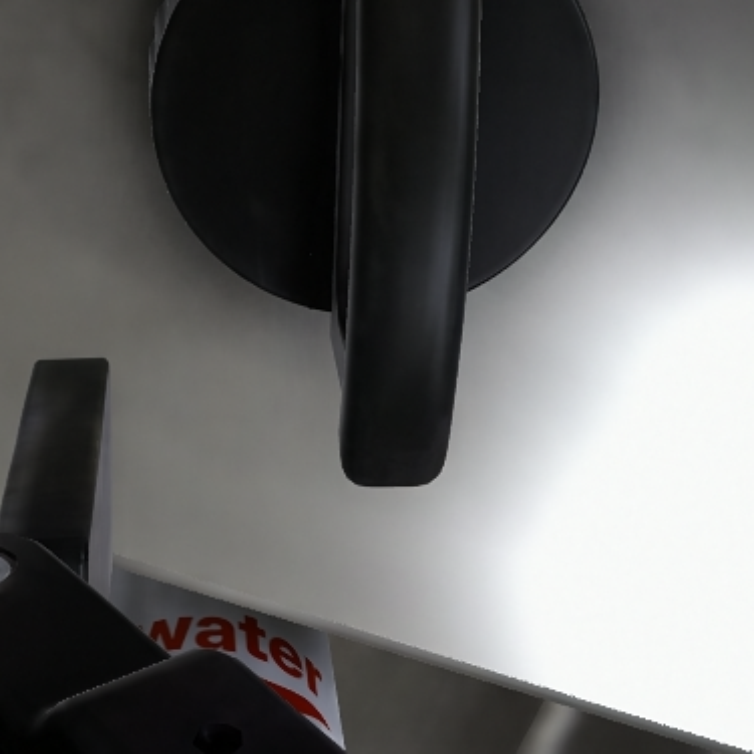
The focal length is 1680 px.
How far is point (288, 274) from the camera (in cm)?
26.2
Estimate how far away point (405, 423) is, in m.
0.228
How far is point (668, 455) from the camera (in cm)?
30.1
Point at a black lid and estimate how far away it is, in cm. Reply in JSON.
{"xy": [429, 81], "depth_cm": 20.5}
